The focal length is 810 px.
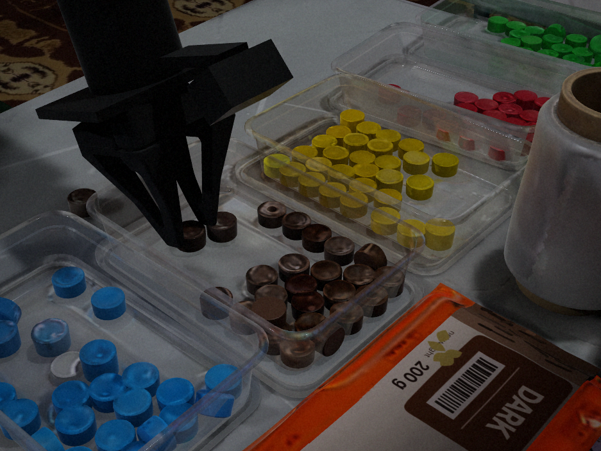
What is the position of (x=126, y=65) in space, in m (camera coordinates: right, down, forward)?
(-0.092, -0.085, 0.431)

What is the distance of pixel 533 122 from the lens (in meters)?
0.616

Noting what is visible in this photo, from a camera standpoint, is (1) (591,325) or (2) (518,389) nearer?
(2) (518,389)

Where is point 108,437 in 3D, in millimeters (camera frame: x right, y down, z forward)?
(-90, 99, 379)

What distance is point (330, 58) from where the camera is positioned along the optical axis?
0.733m

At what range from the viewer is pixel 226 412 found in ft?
1.281

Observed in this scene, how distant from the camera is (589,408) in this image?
0.386m

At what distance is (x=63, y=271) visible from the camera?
47.6 centimetres

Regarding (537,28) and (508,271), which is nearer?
(508,271)

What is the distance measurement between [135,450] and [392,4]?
0.591 m

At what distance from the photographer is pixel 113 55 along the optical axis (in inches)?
16.90

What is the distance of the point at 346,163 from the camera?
0.579 m

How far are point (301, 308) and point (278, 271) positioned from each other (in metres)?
0.042

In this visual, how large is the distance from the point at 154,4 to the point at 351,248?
18.0cm

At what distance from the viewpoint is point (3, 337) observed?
430mm

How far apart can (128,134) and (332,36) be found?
0.385m

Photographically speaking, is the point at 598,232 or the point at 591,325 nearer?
the point at 598,232
